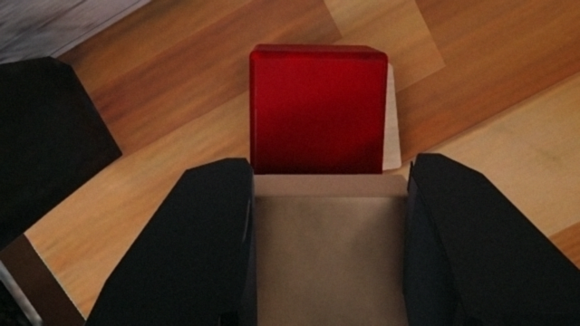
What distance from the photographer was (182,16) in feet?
0.741

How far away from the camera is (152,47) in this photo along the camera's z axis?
22.9 centimetres

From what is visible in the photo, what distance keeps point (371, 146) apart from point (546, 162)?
15.1 cm

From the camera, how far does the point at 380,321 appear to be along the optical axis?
0.329 feet

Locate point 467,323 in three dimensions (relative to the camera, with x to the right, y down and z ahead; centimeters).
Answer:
(2.0, 1.8, 6.4)

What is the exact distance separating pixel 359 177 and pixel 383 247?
0.050 ft

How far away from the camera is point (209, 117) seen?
0.774 feet

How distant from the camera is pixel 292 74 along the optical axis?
118mm

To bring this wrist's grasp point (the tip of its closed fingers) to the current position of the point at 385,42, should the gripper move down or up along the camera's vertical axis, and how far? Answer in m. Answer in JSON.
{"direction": "up", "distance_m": 0.057}

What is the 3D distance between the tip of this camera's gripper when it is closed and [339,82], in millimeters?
30

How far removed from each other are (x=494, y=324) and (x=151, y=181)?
0.199 metres

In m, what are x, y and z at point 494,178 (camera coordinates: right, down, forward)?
(0.088, 0.007, 0.243)

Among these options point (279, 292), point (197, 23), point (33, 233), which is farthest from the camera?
point (33, 233)

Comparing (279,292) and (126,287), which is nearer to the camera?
(126,287)

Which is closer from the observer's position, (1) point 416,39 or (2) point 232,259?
(2) point 232,259

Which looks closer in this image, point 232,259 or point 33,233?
point 232,259

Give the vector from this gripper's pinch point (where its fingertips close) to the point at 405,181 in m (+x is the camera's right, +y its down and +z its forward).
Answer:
(0.014, -0.004, 0.002)

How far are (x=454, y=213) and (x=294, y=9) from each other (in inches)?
6.36

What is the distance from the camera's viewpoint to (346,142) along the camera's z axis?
0.121 meters

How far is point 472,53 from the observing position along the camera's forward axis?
0.754 ft

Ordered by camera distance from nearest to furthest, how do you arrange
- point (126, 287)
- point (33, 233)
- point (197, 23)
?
point (126, 287) → point (197, 23) → point (33, 233)

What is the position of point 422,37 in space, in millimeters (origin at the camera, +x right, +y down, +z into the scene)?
(54, -51, 228)

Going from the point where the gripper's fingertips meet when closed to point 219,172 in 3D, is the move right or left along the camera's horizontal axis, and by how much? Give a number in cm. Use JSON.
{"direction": "left", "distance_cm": 1.8}

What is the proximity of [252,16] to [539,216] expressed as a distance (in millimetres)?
151

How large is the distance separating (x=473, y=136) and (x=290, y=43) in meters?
0.086

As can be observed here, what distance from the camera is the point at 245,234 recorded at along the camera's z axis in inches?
2.96

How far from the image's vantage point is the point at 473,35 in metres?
0.228
